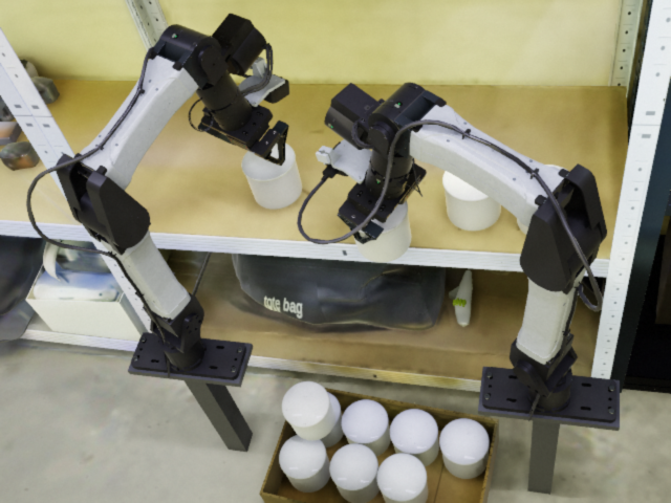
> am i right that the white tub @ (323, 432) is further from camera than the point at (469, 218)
yes
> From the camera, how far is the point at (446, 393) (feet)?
~5.4 feet
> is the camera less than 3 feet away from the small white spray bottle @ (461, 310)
no
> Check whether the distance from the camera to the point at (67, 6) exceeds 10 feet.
no
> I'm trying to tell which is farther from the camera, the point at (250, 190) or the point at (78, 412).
the point at (78, 412)
